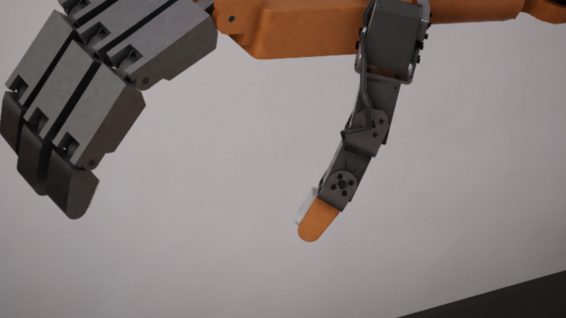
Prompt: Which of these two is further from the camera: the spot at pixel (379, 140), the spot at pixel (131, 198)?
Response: the spot at pixel (131, 198)

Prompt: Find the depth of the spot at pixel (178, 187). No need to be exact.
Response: approximately 7 feet

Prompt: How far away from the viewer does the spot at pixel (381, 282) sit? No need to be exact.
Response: approximately 8 feet

